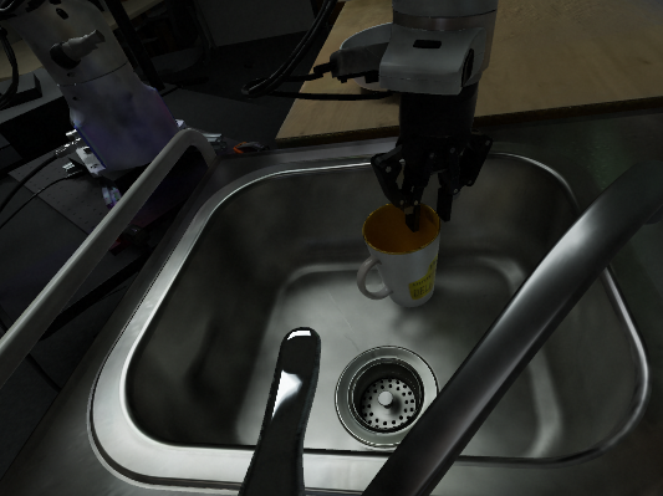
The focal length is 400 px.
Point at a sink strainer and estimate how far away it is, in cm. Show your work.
Location: (386, 382)
Edge pixels: (387, 361), (387, 431)
Apparent size = 431 − 361 = 70 px
Physical size ≈ 8.0 cm
Depth = focal length × physical size / apparent size = 400 × 8.0 / 70 = 45.7 cm
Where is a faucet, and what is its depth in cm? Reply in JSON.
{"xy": [435, 430], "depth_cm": 20.0}
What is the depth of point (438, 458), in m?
0.20
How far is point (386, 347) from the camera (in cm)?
48.6
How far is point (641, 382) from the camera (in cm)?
26.4
